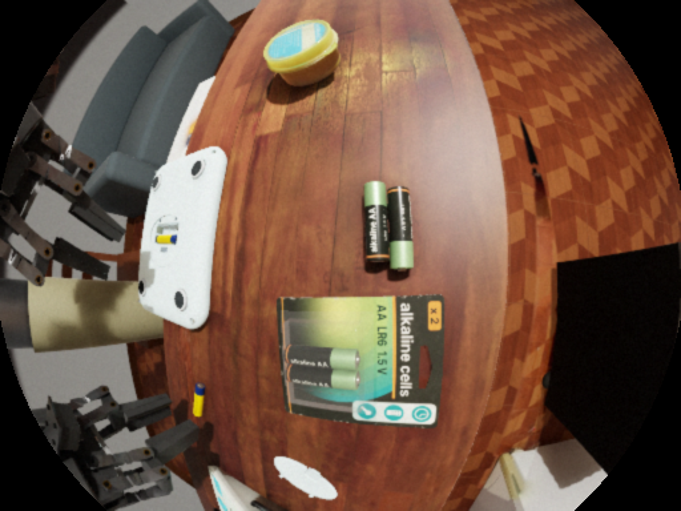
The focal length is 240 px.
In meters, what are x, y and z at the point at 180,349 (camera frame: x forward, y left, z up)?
(0.199, 0.170, -0.099)

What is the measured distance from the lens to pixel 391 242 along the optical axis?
136mm

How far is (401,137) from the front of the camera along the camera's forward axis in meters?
0.152

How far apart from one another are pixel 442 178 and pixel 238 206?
160 millimetres

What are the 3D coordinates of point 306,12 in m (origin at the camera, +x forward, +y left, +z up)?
(0.203, 0.047, 0.333)

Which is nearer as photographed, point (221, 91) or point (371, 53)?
point (371, 53)

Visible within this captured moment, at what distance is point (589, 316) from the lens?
431 millimetres

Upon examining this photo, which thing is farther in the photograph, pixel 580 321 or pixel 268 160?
pixel 580 321

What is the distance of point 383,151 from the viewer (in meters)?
0.155

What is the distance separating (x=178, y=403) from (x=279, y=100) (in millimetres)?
350

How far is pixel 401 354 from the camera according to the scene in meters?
0.138

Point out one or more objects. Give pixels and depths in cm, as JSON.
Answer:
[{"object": "round tub", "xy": [315, 67], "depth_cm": 16.0}]

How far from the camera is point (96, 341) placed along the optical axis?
292 millimetres

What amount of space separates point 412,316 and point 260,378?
0.129 m

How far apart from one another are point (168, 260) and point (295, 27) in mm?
258

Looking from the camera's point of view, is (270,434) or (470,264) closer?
(470,264)

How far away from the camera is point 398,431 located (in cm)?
13.3

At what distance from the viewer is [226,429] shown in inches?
6.89
